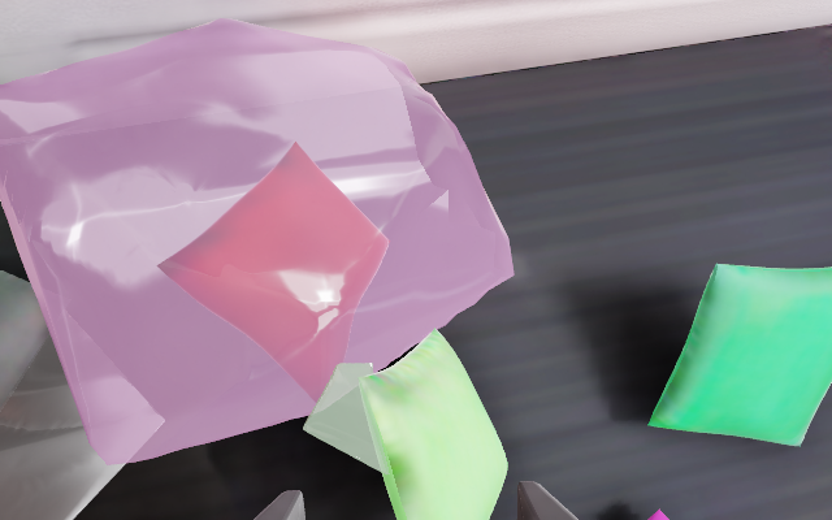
Up or down, and how much, to bring the fingers in line with the surface at (x=716, y=187) in the wrist camera picture in millimeters? Answer: Target offset 17 mm up.
Tell me whether the jaws would still fall short of the translucent purple plastic bag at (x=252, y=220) once pushed 34 mm along their axis. (Y/N) Answer: Y
What's the along-axis gap between the gripper tips and the green packet at (x=768, y=371) in millimeters? Answer: About 64 mm along the axis.
How much higher or lower than the tool line is the translucent purple plastic bag, as seen by the wrist camera in millimeters? Answer: Around 28 mm up, I think.
left or right to line up w/ the translucent purple plastic bag? Answer: Hmm, left.
